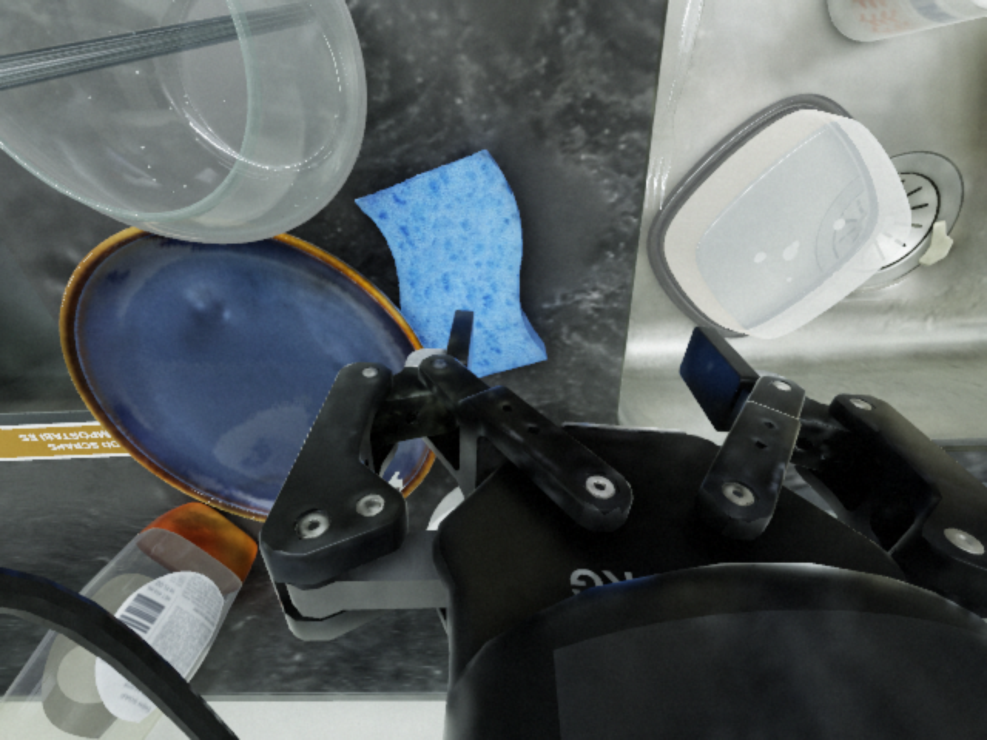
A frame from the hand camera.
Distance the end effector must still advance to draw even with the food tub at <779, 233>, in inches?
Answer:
about 6.7 in
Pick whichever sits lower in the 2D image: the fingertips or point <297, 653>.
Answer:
point <297, 653>
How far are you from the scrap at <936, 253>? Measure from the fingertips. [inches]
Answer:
about 17.0 in
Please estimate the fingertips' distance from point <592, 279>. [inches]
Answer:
about 3.3 in
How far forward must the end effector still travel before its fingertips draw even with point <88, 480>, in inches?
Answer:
about 2.8 in
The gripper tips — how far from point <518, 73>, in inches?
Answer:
about 4.9 in
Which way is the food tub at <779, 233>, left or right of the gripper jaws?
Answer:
right
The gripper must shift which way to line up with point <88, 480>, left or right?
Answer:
left
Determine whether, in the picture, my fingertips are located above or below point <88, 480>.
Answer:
above
